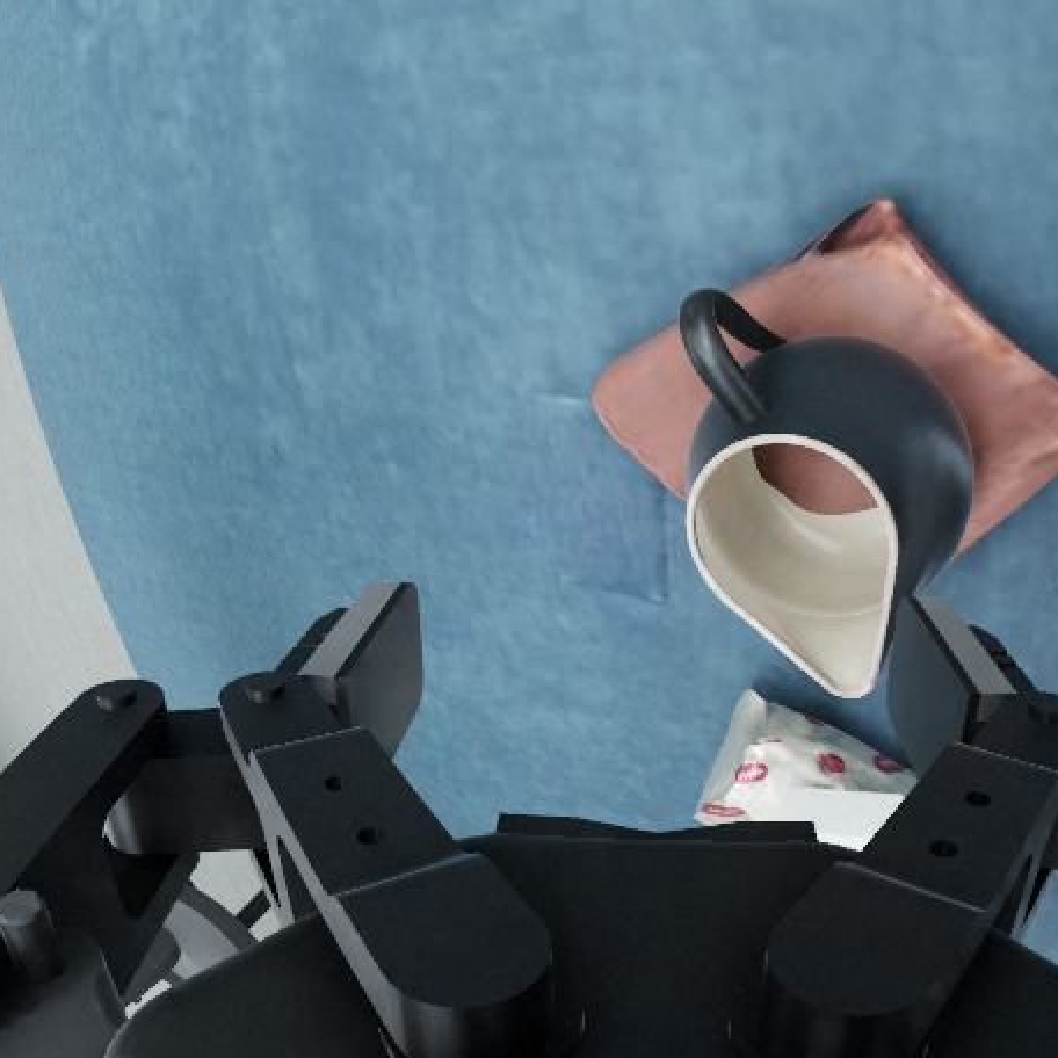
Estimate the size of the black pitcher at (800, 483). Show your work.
Physical size ≈ 9.0 cm
Edges: (754, 627), (849, 336)
Apparent size = √((849 − 754)² + (627 − 336)²) = 306 px
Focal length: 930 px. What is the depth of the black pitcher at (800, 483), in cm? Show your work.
Distance = focal length × physical size / apparent size = 930 × 9.0 / 306 = 27.4 cm
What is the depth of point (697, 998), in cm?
6.2
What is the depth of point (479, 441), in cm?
41.7
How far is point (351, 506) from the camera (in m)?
0.48
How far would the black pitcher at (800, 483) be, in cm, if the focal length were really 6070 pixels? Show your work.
Distance = focal length × physical size / apparent size = 6070 × 9.0 / 306 = 178.5 cm
